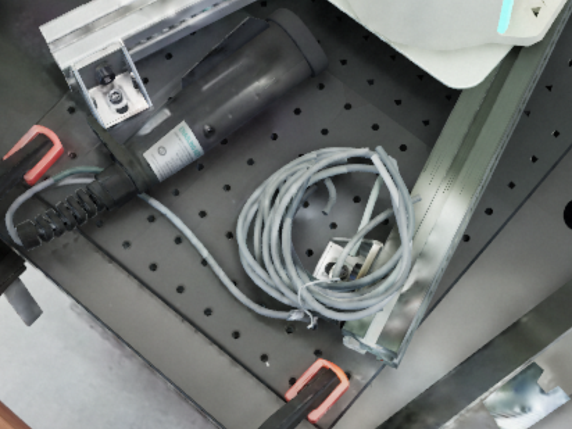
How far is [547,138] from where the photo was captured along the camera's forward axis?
3.332 ft

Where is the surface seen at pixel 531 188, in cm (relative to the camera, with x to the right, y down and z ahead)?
(17.0, -1.8, 100.2)

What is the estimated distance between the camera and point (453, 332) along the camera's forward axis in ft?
3.217

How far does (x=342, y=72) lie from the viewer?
1046mm

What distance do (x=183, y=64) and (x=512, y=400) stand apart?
13.36 inches

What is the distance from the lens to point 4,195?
1020 millimetres

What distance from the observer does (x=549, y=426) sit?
3.123 feet

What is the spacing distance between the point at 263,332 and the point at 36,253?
174 millimetres

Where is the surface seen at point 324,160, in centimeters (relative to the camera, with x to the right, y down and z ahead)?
(2.5, -3.6, 96.7)

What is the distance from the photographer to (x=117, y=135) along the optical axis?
104.0 centimetres

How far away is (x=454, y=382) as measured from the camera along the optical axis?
0.955 m

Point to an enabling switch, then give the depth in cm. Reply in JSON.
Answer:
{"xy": [292, 54], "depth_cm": 102.0}

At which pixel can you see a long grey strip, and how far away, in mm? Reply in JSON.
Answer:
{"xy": [447, 425], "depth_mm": 937}

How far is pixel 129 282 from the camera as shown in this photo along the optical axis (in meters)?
1.011

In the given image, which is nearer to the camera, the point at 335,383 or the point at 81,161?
the point at 335,383

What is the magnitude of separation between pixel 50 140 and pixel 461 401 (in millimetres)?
342

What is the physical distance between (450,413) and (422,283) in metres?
0.086
